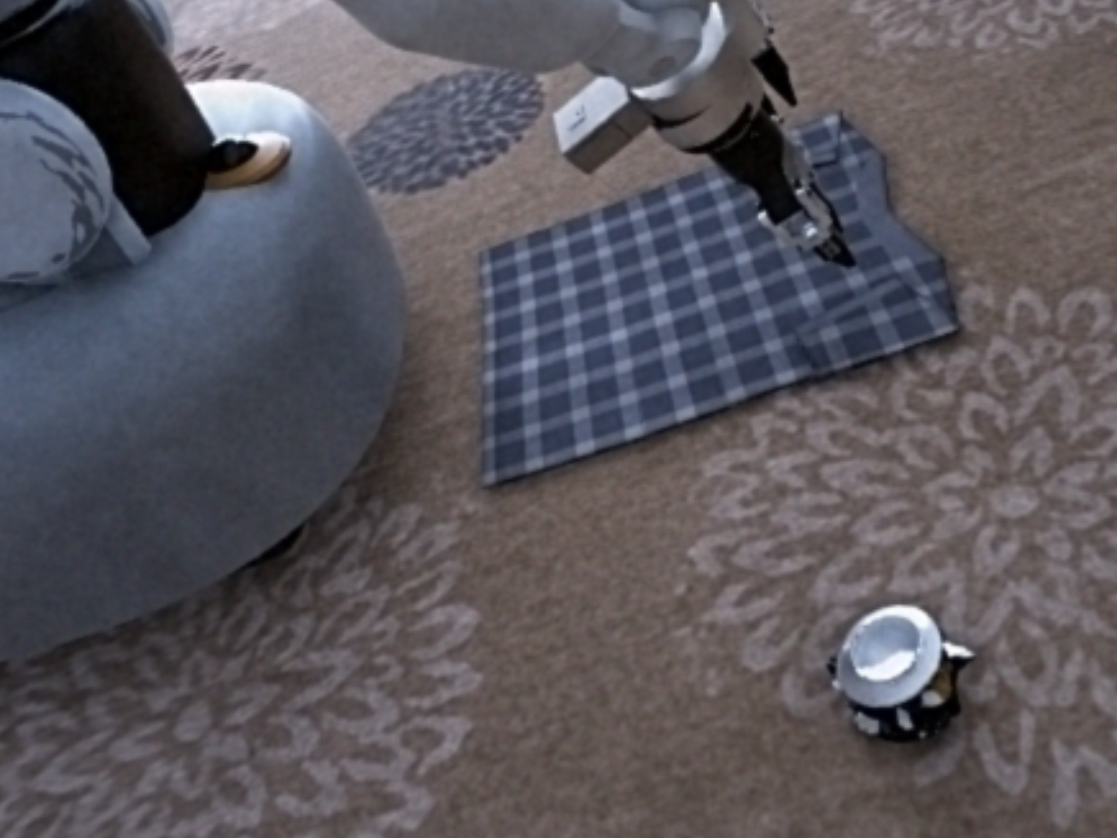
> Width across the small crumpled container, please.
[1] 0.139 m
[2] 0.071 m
[2]
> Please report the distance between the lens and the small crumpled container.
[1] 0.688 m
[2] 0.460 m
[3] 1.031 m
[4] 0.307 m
[1]
